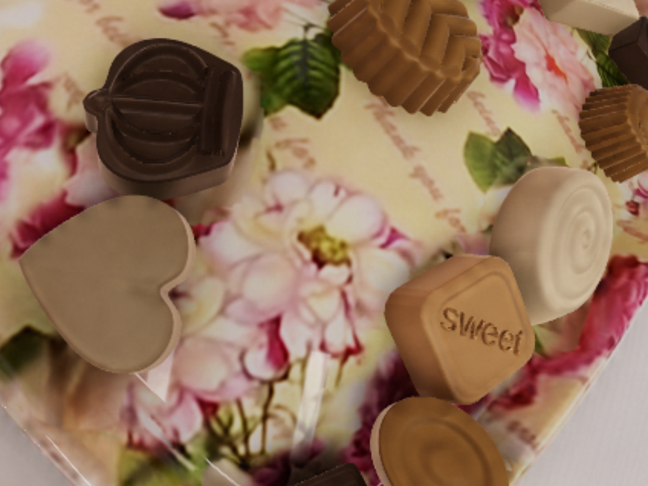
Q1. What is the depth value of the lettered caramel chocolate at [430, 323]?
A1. I'd estimate 0.080 m.

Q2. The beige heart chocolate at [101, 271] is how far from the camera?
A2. 0.062 m, roughly.

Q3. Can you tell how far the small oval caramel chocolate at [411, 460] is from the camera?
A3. It's about 0.070 m away.

